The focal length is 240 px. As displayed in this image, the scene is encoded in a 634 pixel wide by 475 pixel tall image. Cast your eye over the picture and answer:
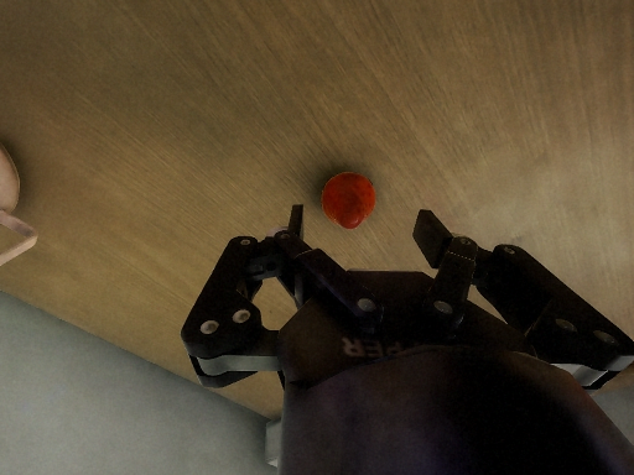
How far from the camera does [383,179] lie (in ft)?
0.673

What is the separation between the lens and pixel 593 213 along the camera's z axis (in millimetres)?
223

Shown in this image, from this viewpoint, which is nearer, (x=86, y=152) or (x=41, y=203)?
(x=86, y=152)

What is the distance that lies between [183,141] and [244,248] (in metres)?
0.131

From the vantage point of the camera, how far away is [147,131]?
18.5cm

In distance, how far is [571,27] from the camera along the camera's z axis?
0.502 ft

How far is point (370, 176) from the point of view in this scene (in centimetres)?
20.4

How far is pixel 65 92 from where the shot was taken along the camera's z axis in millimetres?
171

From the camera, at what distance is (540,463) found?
31 millimetres

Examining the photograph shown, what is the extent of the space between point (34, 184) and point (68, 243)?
0.059m

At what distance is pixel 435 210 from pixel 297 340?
0.635 feet

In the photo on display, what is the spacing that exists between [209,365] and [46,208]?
0.262 meters

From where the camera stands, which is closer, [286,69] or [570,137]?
[286,69]

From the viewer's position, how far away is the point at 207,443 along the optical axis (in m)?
0.372

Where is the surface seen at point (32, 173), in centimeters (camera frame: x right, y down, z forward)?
(-23.6, -5.3, 20.1)

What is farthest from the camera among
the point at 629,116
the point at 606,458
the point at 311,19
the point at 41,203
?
the point at 41,203

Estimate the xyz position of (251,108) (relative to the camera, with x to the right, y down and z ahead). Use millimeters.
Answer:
(-47, -94, 176)

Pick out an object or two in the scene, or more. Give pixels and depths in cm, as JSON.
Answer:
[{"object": "red strawberry toy", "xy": [337, 201], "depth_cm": 17.6}]
